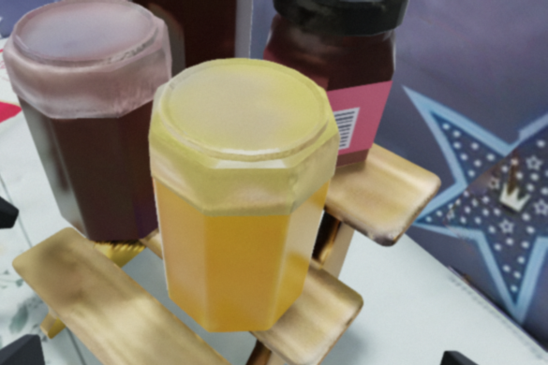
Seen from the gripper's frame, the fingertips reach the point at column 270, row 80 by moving 1 cm right, 5 cm up and 9 cm forward.
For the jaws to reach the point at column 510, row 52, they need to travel 16 cm right, 4 cm up and 20 cm forward.
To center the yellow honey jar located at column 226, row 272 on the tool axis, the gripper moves 1 cm left and 2 cm down.
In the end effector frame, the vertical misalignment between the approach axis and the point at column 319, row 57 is 5 cm up.
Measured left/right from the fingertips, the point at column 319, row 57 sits 3 cm right.
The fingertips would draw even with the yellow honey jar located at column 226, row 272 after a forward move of 7 cm.
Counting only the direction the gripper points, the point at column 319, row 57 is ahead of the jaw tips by 11 cm.
